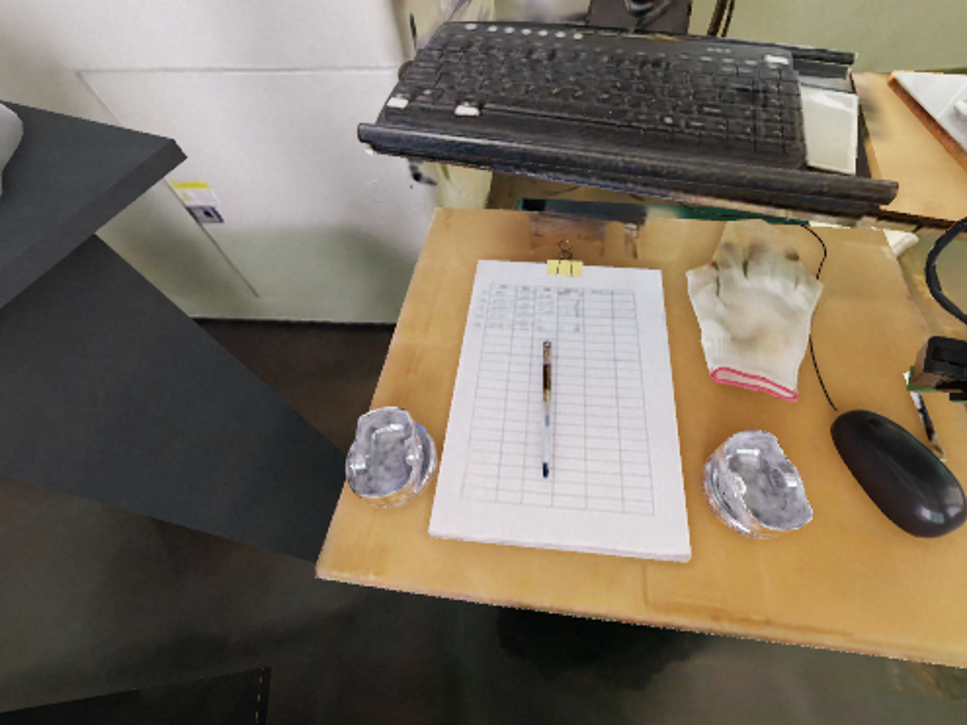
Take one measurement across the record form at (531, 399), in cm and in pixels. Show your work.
Real span: about 21.3 cm
Opposite edges: (453, 392), (675, 414)
Span in the image = sqrt((675 - 453)^2 + (414 - 392)^2) = 223 px
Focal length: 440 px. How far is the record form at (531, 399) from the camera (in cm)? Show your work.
Depth = focal length * real span / span in the image = 440 * 21.3 / 223 = 42.0 cm
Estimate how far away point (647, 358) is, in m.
0.44
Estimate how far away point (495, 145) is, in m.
0.32
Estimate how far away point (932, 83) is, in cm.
35.9
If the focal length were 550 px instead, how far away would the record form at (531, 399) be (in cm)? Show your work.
Depth = focal length * real span / span in the image = 550 * 21.3 / 223 = 52.5 cm
